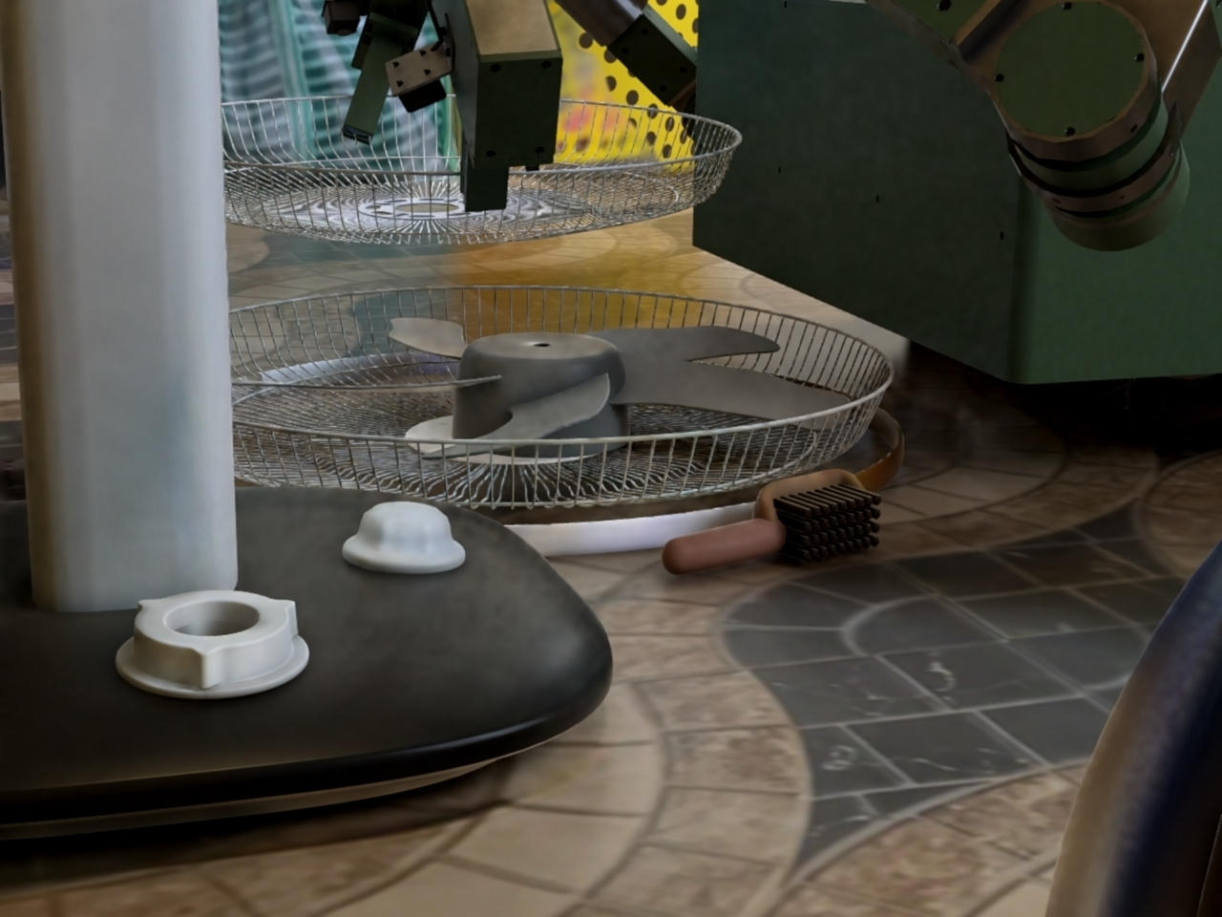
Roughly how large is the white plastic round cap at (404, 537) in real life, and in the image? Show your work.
Actual size ≈ 4.1 cm
Edges: (351, 537), (451, 537)
Size in the image = 451 − 351 = 100 px
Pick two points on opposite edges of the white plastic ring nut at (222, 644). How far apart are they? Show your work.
Actual size ≈ 6.4 cm
Edges: (123, 644), (306, 644)
Size in the image = 306 − 123 = 183 px
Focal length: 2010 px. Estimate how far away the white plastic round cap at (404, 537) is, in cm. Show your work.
Depth = focal length × actual size ÷ size in the image = 2010 × 4.1 ÷ 100 = 82.4 cm
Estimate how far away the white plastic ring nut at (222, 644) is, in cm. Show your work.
Depth = focal length × actual size ÷ size in the image = 2010 × 6.4 ÷ 183 = 70.3 cm
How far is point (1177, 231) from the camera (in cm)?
106.3
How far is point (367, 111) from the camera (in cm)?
151.5
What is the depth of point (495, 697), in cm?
69.5
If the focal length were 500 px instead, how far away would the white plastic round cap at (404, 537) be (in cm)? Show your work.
Depth = focal length × actual size ÷ size in the image = 500 × 4.1 ÷ 100 = 20.5 cm
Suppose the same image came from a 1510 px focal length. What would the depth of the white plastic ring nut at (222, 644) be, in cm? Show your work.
Depth = focal length × actual size ÷ size in the image = 1510 × 6.4 ÷ 183 = 52.8 cm
